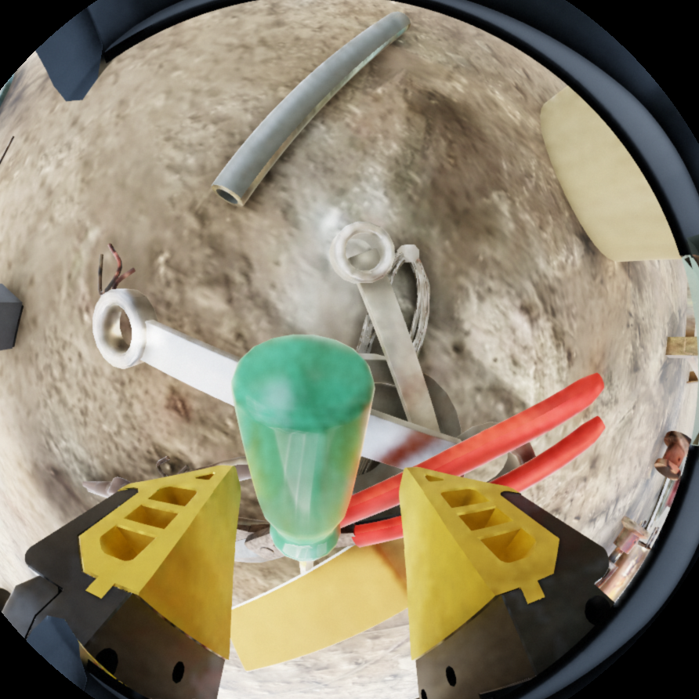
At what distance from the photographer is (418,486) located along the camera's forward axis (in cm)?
7.3

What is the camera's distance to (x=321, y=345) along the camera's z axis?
0.06 metres

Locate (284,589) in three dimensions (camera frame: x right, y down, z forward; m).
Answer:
(-0.037, 0.148, 0.133)

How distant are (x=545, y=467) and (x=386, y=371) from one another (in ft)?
0.31

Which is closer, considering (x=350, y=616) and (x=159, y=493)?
(x=159, y=493)

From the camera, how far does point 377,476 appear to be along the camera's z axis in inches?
6.92

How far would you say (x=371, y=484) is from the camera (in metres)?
0.17

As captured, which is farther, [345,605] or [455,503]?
[345,605]

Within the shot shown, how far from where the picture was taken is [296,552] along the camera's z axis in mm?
93

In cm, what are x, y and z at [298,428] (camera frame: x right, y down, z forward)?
(-0.9, 1.4, 5.0)

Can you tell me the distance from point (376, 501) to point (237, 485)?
0.06 m

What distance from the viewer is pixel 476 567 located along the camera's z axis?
3.6cm

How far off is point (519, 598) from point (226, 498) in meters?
0.08

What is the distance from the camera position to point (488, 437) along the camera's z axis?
99mm

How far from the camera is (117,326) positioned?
131 millimetres

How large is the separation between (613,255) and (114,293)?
448 mm

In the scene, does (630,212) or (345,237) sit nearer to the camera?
(345,237)

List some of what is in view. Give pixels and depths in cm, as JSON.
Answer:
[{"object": "green handled screwdriver", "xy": [308, 399], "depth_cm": 5.2}, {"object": "silver ring spanner", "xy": [170, 344], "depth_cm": 12.0}, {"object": "red handled pliers", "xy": [494, 447], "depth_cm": 9.8}, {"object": "grey pipe", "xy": [295, 117], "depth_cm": 13.7}]
